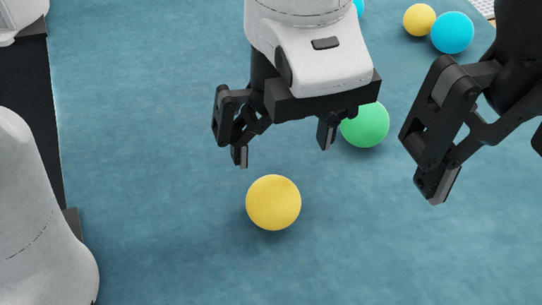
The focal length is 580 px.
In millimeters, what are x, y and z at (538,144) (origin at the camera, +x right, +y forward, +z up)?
(176, 384, 5)

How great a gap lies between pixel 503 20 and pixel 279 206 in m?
0.381

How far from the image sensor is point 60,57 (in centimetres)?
83.5

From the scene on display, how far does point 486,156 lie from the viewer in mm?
760

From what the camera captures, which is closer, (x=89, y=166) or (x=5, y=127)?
(x=5, y=127)

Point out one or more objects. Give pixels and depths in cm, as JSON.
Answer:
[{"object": "large blue ball", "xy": [459, 29], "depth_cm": 84.9}, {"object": "small yellow ball", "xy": [424, 16], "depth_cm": 88.3}]

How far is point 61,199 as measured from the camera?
1.161 metres

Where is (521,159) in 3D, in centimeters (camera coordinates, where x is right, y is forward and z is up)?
(32.7, 76.0, -1.0)

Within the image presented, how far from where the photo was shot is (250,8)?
45.8 cm

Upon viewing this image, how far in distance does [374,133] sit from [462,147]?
1.340 ft

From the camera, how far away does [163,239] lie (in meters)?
0.647

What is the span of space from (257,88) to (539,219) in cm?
40.1

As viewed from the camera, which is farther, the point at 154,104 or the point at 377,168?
the point at 154,104

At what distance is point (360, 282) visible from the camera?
2.058 feet

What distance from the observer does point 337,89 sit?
438 millimetres

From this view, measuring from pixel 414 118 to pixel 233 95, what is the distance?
252mm

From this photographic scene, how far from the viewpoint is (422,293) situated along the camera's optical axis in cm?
62.3

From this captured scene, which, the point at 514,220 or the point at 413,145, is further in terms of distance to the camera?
the point at 514,220
